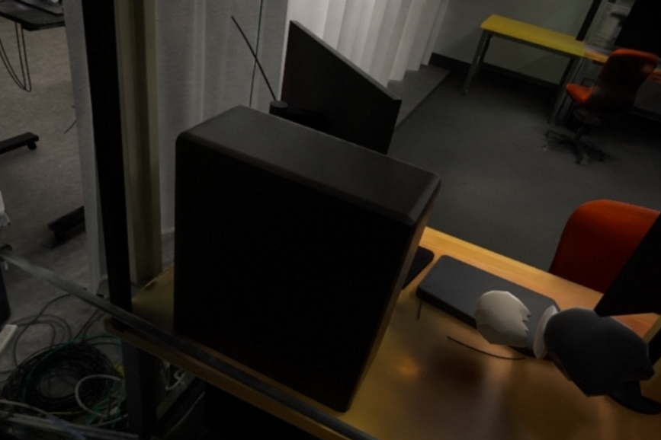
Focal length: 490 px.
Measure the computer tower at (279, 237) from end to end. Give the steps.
Real size ≈ 53.3 cm
Edges: (233, 359), (320, 131)
Size in pixels = sqrt((320 - 233)^2 + (359 - 131)^2) = 244 px
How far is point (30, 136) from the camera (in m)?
2.994
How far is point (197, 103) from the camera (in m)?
2.353
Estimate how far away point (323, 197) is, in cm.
78.6
